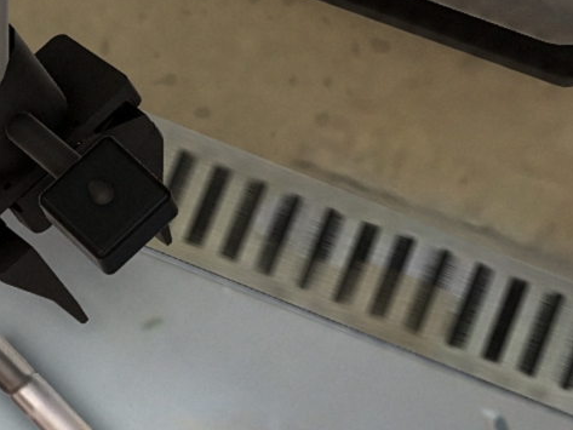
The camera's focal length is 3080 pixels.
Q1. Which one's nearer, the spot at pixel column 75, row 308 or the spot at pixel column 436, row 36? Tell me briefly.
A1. The nearer one is the spot at pixel column 75, row 308.

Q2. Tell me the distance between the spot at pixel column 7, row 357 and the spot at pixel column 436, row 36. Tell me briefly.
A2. Around 3.0 feet, point to point.

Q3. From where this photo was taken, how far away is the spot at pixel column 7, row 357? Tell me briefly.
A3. It's 4.7 feet away.

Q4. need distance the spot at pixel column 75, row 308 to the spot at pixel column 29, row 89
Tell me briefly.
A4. Approximately 0.4 feet.

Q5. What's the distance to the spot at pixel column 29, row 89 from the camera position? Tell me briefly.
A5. 4.3 feet or so.

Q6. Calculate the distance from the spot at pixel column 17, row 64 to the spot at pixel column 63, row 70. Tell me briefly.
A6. I get 0.2 feet.

